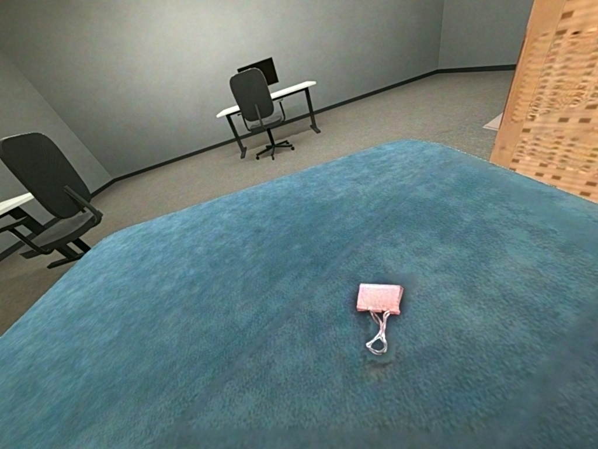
Relative to the camera, the pink binder clip near (382,299) sits at a depth of 17.9 cm.
From the lens, point (361,325) is about 17.4 cm away.
The distance between the lens and point (558,337) is 13.5 cm.
The distance between the lens and point (261,325) is 19.8 cm.
The 3D distance between the pink binder clip near (382,299) and point (574,124) comes to 44.0 cm.
In this photo, of point (405,379) and point (354,268), the more distant one is point (354,268).
Looking at point (574,124) and point (521,390), the camera sits closer to point (521,390).
Measured point to point, point (354,268) and point (521,390) are 13.2 cm apart.
